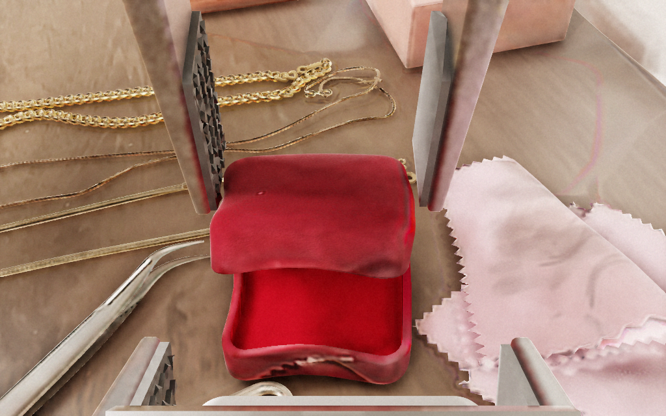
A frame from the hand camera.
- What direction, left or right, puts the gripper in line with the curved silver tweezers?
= left
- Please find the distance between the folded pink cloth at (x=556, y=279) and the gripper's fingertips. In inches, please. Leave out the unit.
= 3.7
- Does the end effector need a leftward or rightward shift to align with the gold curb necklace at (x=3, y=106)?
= left
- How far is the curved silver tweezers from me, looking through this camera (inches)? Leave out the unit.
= 8.1
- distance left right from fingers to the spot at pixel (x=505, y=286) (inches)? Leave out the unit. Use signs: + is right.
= 2.0
